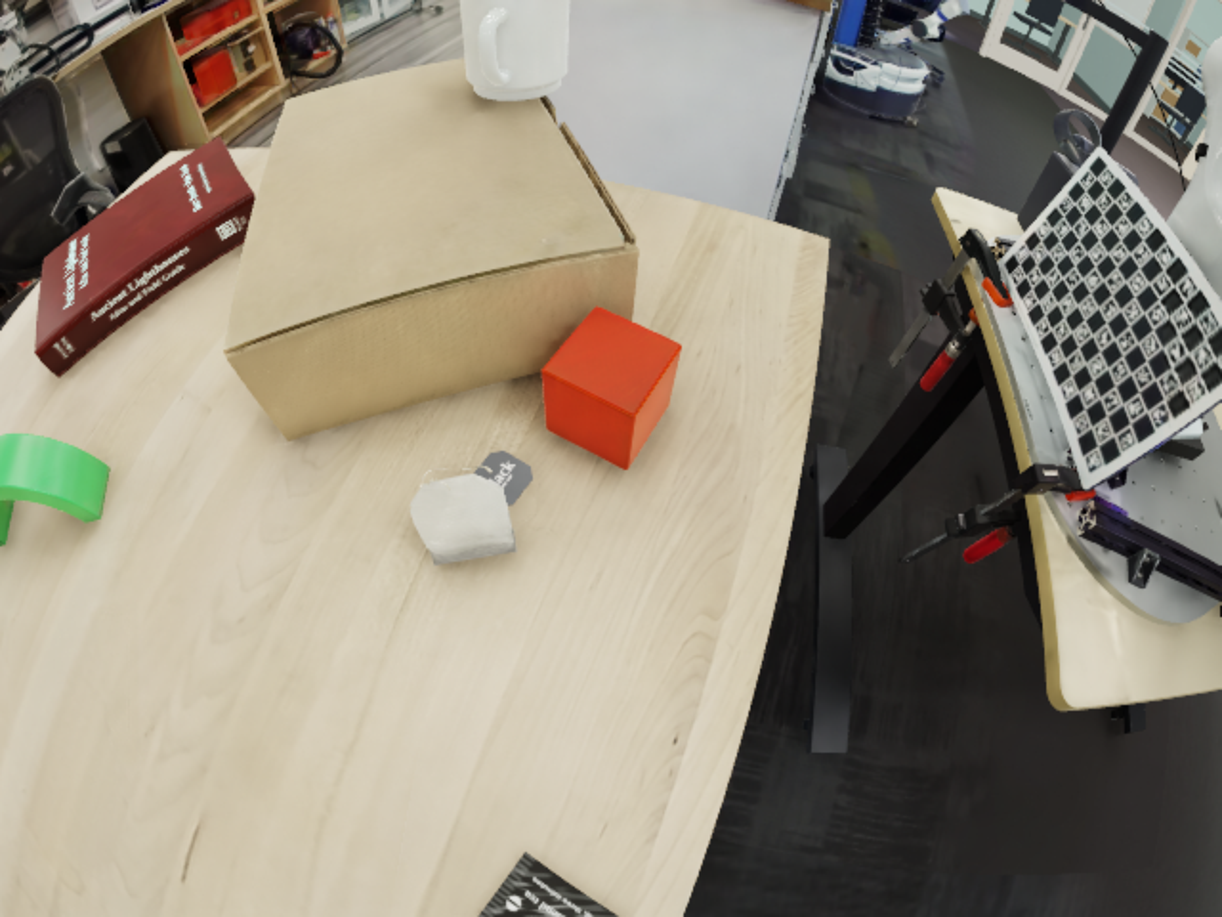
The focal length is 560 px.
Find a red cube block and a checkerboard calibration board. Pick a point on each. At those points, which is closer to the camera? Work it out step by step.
Red cube block: pixel (629, 386), depth ≈ 25.6 cm
Checkerboard calibration board: pixel (1110, 388), depth ≈ 35.6 cm
Depths: 25.6 < 35.6
Closer: red cube block
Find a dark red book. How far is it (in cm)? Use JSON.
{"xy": [140, 245], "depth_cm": 34.5}
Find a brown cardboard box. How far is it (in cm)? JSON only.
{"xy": [340, 291], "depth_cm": 24.1}
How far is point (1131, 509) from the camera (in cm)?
38.8
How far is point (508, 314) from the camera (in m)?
0.277
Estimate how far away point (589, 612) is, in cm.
25.7
